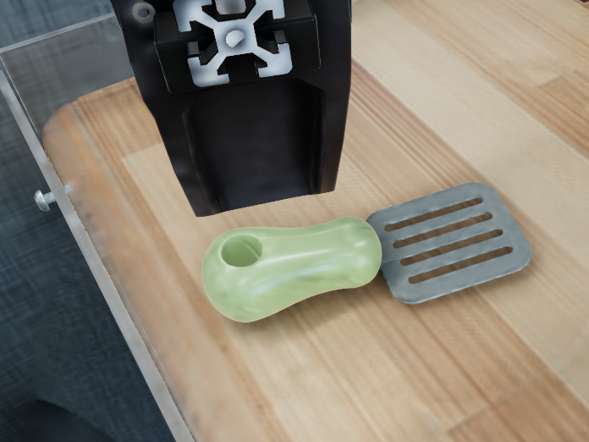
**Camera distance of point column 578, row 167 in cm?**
20.7 cm

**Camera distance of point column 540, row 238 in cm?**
19.0 cm

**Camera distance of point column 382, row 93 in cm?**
24.1 cm

